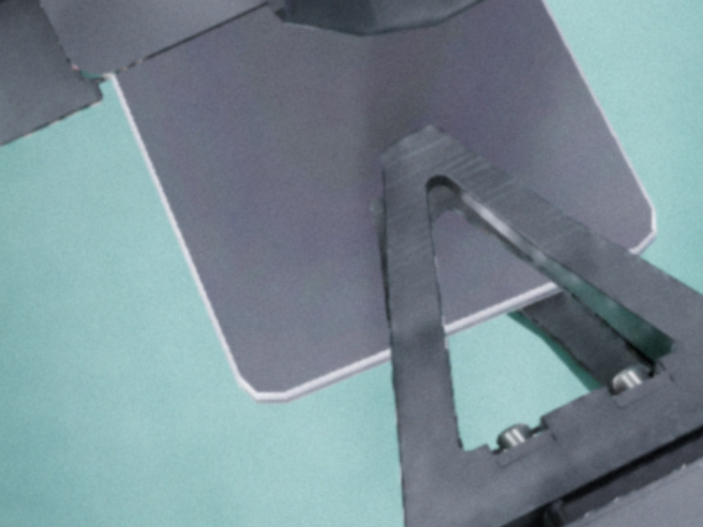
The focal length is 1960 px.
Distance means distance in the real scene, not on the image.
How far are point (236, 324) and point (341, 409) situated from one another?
15.1 centimetres

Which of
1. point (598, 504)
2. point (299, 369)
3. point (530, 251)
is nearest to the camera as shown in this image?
point (598, 504)

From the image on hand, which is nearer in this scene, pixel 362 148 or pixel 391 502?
pixel 362 148

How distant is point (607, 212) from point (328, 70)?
6.1 centimetres

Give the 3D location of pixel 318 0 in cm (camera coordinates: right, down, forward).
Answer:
(-0.5, -3.9, 29.0)

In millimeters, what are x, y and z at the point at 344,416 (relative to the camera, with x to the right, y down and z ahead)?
(-2, 40, 510)

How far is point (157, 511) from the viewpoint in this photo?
0.504 meters

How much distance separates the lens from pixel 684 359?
1.011 feet

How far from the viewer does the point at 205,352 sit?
513 mm

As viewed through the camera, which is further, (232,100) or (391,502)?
(391,502)

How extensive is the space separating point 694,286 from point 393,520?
0.101 m

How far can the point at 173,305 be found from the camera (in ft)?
1.692

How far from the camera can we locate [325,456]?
1.665ft

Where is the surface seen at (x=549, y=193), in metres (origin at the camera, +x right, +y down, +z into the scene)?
(0.037, -0.013, 0.369)

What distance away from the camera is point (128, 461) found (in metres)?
0.507

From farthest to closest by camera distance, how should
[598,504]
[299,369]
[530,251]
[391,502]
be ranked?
[391,502] > [299,369] > [530,251] > [598,504]

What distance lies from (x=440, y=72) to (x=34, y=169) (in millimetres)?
176

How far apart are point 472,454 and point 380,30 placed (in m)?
0.068

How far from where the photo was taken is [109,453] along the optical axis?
507 millimetres

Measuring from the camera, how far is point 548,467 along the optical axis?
11.85 inches

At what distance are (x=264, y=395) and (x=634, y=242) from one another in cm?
7.5

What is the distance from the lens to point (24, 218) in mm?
520

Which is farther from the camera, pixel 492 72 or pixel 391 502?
pixel 391 502
